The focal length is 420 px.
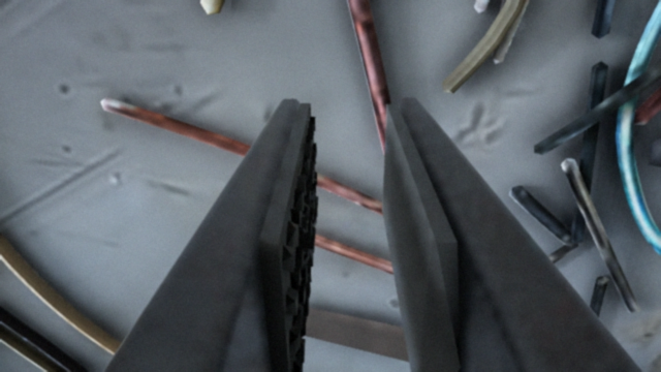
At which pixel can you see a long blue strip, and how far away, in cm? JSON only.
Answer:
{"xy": [653, 236], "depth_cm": 14.4}

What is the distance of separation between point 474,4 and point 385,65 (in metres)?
0.030

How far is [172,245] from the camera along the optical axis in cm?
16.1

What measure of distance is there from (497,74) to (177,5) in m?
0.097

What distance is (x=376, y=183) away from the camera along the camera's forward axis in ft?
0.482

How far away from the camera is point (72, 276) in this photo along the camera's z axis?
169 mm

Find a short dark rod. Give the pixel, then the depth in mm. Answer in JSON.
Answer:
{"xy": [539, 212], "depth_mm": 146}

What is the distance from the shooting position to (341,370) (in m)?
0.189

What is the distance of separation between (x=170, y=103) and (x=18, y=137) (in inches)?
2.17

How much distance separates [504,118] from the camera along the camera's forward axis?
13.6cm

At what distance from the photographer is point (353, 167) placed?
145 mm

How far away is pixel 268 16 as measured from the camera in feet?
0.405

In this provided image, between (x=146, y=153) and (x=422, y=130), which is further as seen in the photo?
(x=146, y=153)

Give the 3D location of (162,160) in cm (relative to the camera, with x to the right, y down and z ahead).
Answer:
(-5.7, -0.9, 14.5)

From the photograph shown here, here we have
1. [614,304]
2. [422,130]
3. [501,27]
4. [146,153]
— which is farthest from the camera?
[614,304]

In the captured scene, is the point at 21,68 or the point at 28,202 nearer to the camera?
the point at 21,68

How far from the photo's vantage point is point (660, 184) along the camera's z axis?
0.145 meters

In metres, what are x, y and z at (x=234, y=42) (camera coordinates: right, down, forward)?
(-0.029, -0.043, 0.127)

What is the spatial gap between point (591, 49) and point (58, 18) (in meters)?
0.158

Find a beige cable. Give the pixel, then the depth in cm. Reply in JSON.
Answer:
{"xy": [103, 337], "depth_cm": 17.8}
